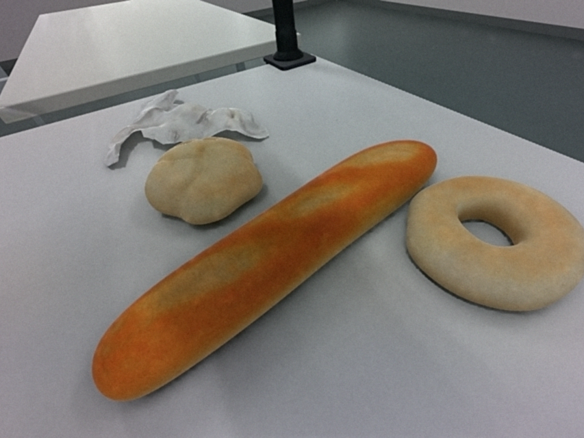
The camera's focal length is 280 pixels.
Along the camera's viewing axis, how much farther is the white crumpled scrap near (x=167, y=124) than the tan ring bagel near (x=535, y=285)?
19.8 cm
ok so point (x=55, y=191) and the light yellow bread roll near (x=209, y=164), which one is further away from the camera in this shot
point (x=55, y=191)
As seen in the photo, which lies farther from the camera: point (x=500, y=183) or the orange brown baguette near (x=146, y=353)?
point (x=500, y=183)
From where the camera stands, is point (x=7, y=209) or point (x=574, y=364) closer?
point (x=574, y=364)
